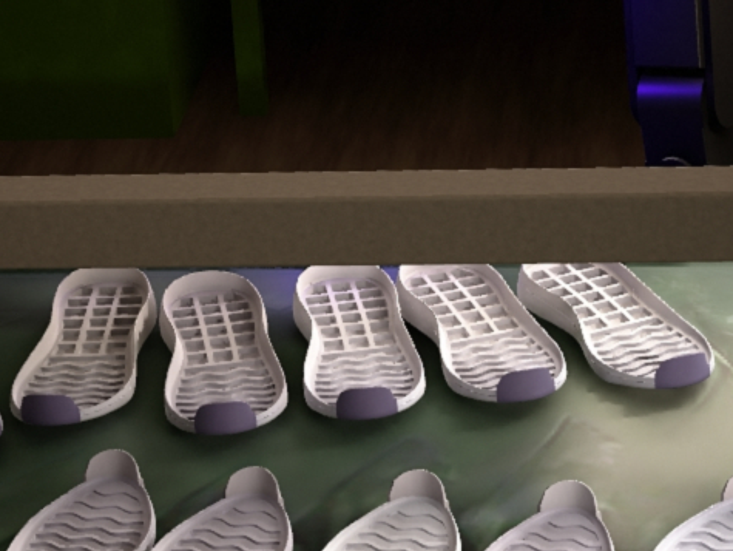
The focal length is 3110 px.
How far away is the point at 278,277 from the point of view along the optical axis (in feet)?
7.296

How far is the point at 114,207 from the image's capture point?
1249 mm

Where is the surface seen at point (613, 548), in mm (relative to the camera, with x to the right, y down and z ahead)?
(143, 158, 1801)

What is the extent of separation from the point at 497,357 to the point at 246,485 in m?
0.256

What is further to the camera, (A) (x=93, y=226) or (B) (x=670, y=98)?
(B) (x=670, y=98)

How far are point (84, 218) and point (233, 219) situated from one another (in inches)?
2.40

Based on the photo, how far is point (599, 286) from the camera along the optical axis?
2152 millimetres

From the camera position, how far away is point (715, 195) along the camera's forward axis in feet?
4.003

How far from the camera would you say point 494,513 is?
1878mm

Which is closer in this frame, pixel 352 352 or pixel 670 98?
pixel 352 352

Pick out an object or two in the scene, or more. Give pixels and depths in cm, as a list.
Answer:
- sole [246, 548]: 183.4 cm

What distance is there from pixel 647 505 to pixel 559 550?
0.298 feet

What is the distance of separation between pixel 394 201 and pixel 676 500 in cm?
68.8

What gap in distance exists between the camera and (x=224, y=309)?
2138 mm

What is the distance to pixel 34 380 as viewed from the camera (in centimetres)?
207.3

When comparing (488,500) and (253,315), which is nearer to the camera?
(488,500)

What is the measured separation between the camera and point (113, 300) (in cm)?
216.8

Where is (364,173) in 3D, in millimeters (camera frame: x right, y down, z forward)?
(-1, -41, 1260)
